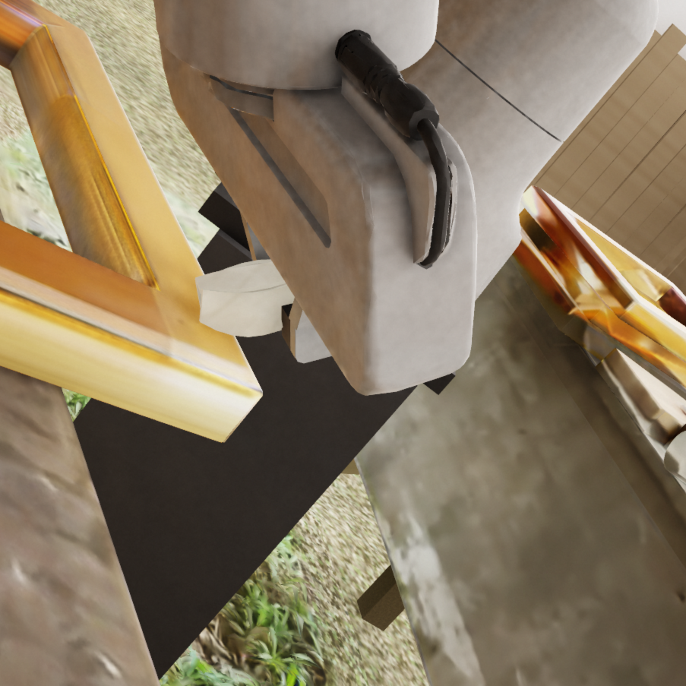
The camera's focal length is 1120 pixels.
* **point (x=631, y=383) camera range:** 1207mm
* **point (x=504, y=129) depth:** 595mm
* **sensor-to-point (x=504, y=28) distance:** 578mm
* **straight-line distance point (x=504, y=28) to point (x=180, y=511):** 330mm
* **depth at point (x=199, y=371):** 388mm
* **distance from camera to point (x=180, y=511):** 666mm
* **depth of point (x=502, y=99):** 588mm
